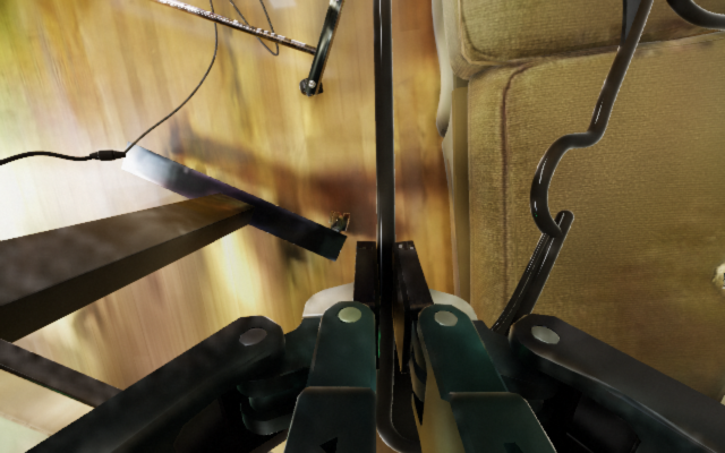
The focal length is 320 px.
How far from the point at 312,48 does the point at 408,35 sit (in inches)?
10.38

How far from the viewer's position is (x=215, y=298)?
103.9 centimetres

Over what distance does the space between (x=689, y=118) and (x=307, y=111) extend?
773 mm

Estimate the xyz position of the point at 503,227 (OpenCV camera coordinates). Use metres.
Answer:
(0.202, 0.001, 0.464)

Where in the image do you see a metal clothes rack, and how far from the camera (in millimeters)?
(330, 22), 742 millimeters

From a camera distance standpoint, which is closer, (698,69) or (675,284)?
(698,69)

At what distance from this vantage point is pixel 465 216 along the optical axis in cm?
61.1

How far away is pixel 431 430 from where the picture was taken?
0.061 metres

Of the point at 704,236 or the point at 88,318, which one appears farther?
the point at 88,318

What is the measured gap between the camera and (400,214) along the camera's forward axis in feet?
3.121

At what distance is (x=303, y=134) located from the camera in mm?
916

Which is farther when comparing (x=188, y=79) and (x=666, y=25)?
(x=188, y=79)

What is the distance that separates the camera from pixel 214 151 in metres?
0.937

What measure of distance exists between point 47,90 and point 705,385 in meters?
1.627

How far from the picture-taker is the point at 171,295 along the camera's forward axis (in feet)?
3.422

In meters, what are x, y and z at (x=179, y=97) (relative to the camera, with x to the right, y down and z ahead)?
(-0.513, -0.361, 0.911)

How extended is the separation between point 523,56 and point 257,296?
0.926m

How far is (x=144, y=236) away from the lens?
48.9 cm
